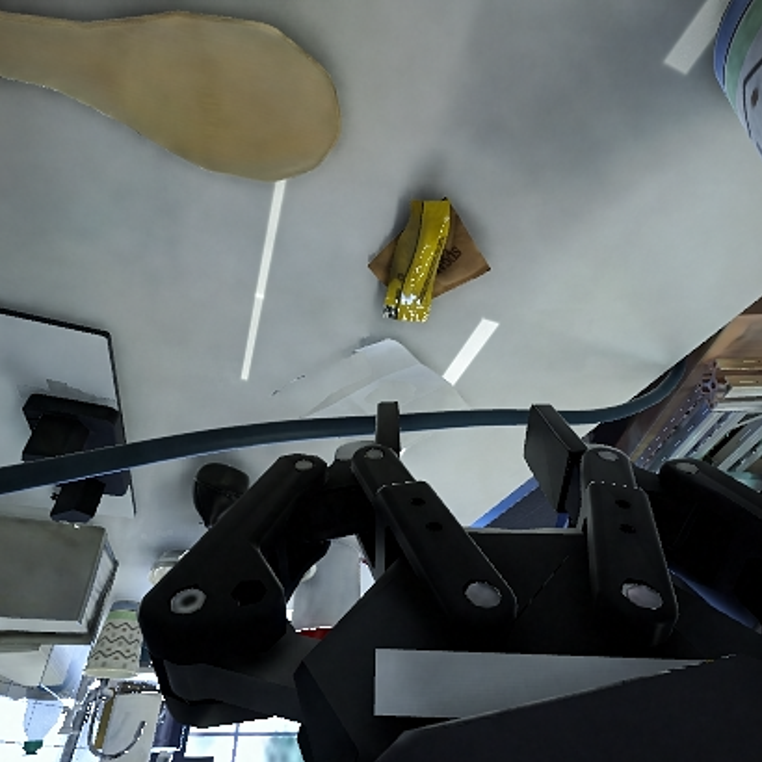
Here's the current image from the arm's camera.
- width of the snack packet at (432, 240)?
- 1.0 inches or so.
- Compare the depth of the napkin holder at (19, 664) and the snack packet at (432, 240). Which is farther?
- That would be the napkin holder.
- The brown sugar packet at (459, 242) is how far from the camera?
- The brown sugar packet at (459, 242) sits about 10.1 inches away.
